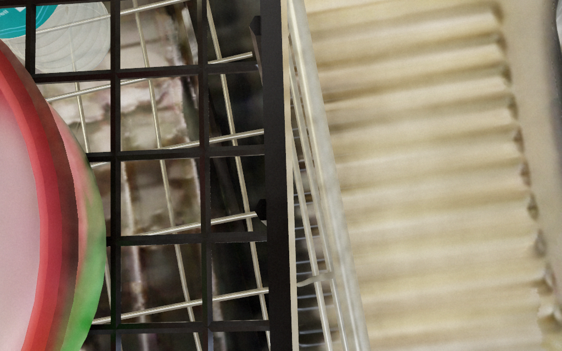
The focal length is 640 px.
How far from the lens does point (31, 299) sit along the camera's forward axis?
0.131 m

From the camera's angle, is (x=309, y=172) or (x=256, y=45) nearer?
(x=256, y=45)

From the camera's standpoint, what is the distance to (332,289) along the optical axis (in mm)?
248

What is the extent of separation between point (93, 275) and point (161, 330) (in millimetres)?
23

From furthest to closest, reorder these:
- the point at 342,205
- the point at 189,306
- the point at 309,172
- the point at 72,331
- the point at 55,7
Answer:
the point at 189,306, the point at 55,7, the point at 309,172, the point at 342,205, the point at 72,331

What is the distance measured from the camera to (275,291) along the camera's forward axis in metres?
0.064

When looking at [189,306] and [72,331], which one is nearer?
[72,331]

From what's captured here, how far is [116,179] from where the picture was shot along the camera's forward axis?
15.8 cm

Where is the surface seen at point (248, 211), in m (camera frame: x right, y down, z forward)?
(-0.019, 0.021, 0.380)

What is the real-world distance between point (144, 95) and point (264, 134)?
403 millimetres

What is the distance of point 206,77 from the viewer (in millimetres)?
159

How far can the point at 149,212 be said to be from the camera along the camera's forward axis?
0.440 metres

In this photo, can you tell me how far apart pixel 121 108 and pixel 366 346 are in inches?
12.31

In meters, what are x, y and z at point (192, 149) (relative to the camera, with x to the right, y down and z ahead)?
(-0.021, -0.006, 0.157)

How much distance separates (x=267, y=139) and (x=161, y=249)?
14.99 inches

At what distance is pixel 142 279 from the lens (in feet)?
1.421

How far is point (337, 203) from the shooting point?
0.200 metres
